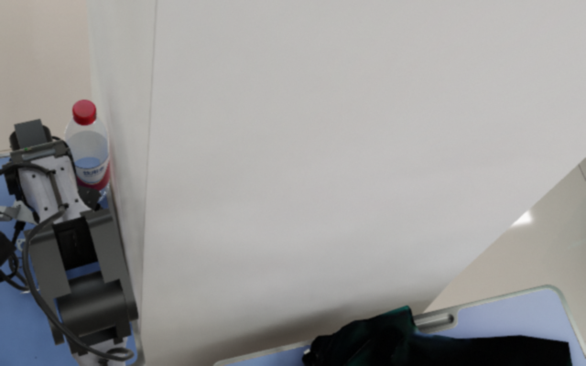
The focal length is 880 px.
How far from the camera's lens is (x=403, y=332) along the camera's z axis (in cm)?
128.8

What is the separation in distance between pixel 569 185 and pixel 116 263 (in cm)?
185.4

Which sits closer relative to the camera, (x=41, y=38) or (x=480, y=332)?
(x=480, y=332)

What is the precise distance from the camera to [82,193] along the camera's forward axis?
1267 millimetres

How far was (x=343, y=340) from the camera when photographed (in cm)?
126.7

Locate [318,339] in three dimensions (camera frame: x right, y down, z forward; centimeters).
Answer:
(3.7, 22.9, 127.7)

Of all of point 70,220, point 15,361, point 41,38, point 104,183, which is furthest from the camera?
point 41,38

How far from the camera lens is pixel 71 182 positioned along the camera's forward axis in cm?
101.7

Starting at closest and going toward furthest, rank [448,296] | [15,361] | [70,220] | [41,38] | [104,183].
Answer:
[70,220] < [15,361] < [104,183] < [448,296] < [41,38]

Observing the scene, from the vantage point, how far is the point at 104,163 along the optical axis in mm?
1295

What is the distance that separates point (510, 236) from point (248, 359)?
126.6 cm

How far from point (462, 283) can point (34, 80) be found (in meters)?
1.263

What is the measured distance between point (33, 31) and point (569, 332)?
167.6cm

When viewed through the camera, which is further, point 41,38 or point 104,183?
point 41,38

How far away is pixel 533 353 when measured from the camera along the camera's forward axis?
136.5cm

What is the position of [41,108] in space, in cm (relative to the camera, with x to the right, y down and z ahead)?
(-66.5, -19.8, 231.8)

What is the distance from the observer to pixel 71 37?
2.436 m

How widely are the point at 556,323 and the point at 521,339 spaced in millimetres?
91

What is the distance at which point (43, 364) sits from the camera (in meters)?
1.254

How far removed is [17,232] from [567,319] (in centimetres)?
87.6

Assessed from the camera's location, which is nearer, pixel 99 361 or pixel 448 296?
pixel 99 361

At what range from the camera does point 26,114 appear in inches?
90.59

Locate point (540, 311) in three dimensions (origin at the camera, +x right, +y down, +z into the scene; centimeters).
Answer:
(40.5, 21.0, 143.0)
